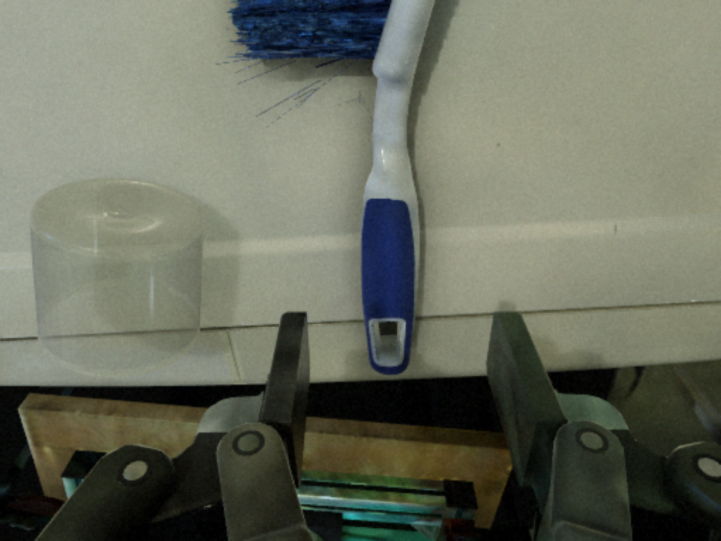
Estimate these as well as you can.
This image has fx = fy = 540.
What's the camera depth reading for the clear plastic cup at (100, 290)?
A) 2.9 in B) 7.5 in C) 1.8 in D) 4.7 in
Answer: B
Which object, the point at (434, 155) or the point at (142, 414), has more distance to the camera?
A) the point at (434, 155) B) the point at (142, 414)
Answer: B
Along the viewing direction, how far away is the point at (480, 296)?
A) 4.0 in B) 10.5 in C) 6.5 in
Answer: B
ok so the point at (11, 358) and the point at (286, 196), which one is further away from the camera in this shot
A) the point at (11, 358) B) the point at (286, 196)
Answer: A
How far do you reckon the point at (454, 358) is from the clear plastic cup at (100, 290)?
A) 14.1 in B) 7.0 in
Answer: B
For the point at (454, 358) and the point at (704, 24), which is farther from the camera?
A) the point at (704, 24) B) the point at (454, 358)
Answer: B
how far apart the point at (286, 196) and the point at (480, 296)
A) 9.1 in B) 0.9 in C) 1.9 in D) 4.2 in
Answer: D
